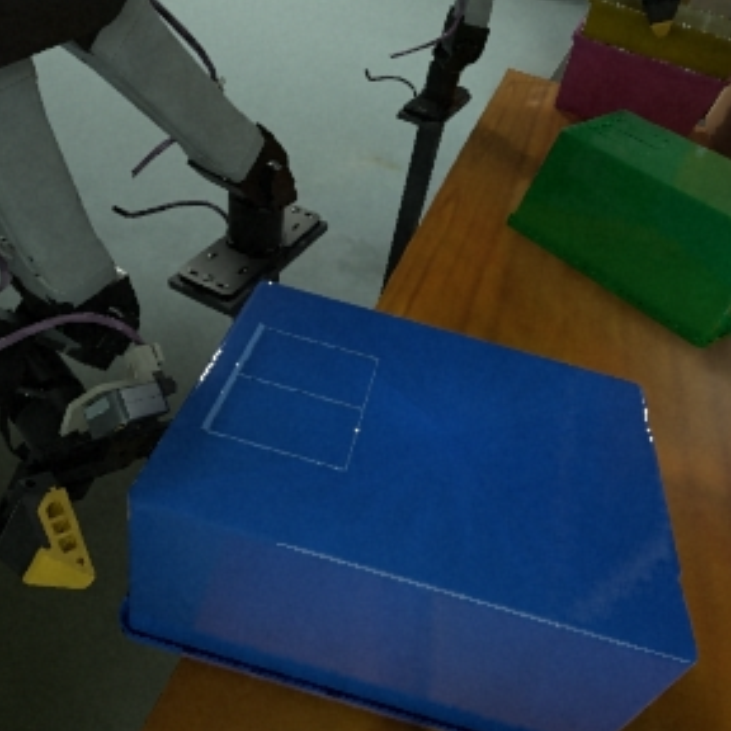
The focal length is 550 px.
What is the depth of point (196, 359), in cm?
169.1
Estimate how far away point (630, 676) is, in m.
0.27
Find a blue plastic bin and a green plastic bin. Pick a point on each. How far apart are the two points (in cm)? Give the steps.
Blue plastic bin: pixel (427, 557), depth ≈ 26.2 cm
Green plastic bin: pixel (610, 196), depth ≈ 68.2 cm
Offset in the image plane ≈ 39.5 cm
Depth offset = 68.2 − 26.2 = 42.0 cm
Straight-line distance = √(offset in the image plane² + depth offset²) = √(39.5² + 42.0²) = 57.7 cm
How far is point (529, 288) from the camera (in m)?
0.69
